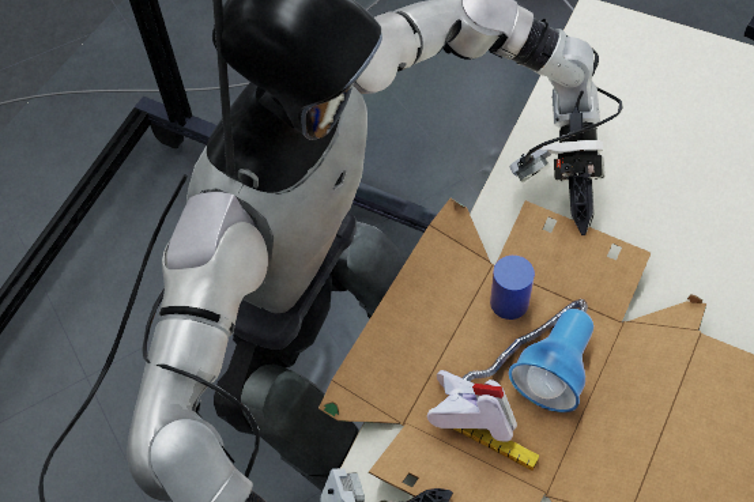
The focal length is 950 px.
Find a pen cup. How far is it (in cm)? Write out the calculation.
Pixel: (505, 305)
Edges: (492, 284), (532, 291)
Size in pixels = √((532 - 492)² + (291 - 284)²) = 41 px
Physical size ≈ 4.9 cm
Depth = focal length · physical size / size in pixels = 950 · 4.9 / 41 = 113.5 cm
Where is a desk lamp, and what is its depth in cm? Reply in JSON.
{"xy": [538, 366], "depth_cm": 106.9}
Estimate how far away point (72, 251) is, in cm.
216.1
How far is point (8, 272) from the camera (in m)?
2.125
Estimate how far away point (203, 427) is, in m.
0.815
